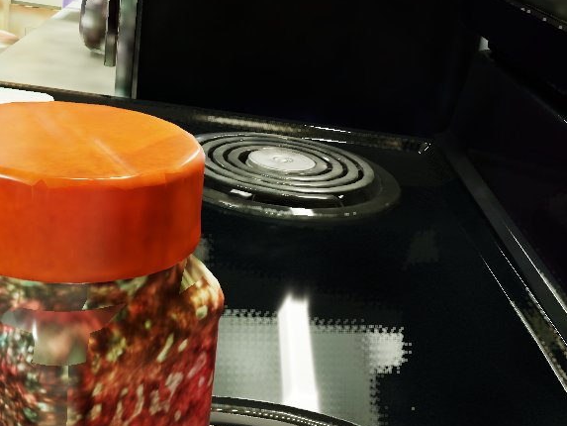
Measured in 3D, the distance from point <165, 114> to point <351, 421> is 47.0 cm.
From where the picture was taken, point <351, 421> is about 39.2 cm away.
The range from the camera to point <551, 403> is 43.3 cm.
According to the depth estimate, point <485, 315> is 51.5 cm from the camera.
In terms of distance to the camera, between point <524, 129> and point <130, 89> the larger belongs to point <130, 89>.
